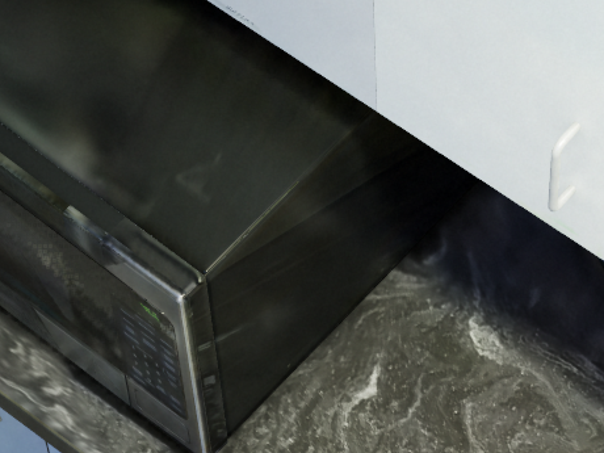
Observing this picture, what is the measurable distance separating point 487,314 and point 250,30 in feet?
1.43

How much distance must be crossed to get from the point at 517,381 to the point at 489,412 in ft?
0.16

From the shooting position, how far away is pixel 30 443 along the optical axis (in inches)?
125.47

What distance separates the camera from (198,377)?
2.89 meters

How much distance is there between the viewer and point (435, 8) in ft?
8.22

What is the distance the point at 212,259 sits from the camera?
9.112 feet

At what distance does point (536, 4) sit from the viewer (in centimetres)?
238.9

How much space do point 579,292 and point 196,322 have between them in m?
0.51

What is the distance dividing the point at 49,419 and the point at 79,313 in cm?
16.0

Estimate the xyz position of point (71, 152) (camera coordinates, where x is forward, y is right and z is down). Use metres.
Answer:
(2.844, -0.221, -0.070)

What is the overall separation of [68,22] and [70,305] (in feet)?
0.94

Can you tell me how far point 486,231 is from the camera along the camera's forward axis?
10.433 ft

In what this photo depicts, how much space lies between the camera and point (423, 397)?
10.100ft

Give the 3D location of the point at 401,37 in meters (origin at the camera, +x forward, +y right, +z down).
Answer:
(2.583, 0.086, -0.164)

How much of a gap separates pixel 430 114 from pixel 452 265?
53.0 cm

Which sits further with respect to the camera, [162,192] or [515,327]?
[515,327]

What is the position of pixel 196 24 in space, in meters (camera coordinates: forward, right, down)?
(2.915, -0.104, -0.199)

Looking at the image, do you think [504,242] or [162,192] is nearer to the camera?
[162,192]

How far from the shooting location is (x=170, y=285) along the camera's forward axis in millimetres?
2762

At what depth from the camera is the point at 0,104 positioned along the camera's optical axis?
2876 millimetres

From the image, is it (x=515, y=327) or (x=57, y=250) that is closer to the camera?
(x=57, y=250)
